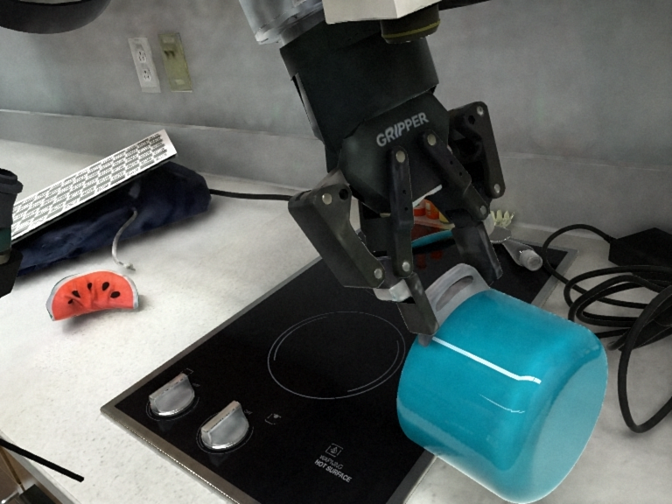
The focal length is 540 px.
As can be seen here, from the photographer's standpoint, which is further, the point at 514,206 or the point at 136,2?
the point at 136,2

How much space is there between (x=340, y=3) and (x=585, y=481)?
36.8 cm

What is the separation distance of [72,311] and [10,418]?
5.88 inches

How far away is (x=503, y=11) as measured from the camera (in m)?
0.674

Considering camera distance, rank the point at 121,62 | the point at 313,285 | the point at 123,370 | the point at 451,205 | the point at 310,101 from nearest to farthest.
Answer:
the point at 310,101
the point at 451,205
the point at 123,370
the point at 313,285
the point at 121,62

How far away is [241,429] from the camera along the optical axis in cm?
46.3

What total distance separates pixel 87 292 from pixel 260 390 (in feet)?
0.957

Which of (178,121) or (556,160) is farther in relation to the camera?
(178,121)

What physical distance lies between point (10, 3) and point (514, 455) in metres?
0.324

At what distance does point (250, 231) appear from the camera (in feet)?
2.830

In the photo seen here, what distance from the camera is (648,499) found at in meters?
0.371

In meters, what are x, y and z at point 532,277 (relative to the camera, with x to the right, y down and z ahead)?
(0.231, 0.030, 0.630)

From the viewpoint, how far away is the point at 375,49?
25.4cm

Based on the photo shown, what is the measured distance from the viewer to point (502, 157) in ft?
2.425

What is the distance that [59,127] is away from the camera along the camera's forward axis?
1494 mm

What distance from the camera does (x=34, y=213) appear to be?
2.952 feet

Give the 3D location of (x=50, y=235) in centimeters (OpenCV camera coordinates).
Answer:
(-43.0, -2.4, 80.7)

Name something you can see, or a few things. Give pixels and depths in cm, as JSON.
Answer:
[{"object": "stove knob", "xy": [174, 391], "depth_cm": 50.5}, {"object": "flat panel", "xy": [158, 147], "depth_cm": 100.6}, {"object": "blue pot", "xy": [465, 396], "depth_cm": 28.9}, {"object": "dark blue cloth", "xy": [176, 195], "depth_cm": 89.2}, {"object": "coiled black power cable", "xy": [628, 278], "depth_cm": 44.9}]
